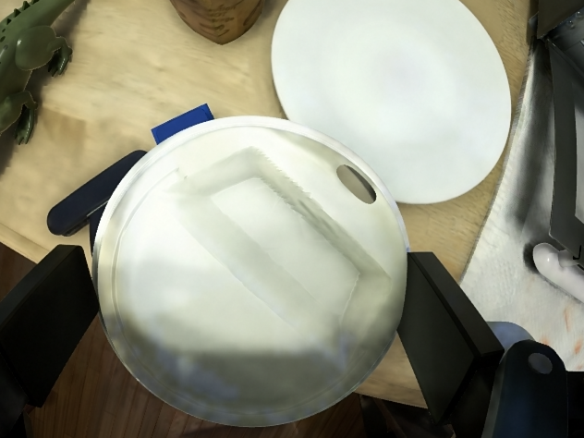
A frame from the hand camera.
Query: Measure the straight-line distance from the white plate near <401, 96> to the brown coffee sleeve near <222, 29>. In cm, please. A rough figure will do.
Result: 12cm
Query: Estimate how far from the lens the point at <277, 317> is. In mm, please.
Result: 79mm
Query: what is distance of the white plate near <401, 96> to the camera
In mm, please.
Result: 202mm
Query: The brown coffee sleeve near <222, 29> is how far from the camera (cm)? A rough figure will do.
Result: 17cm
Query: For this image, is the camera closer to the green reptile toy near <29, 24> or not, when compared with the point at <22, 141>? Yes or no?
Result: yes
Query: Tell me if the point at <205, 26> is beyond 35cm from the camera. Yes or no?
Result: no
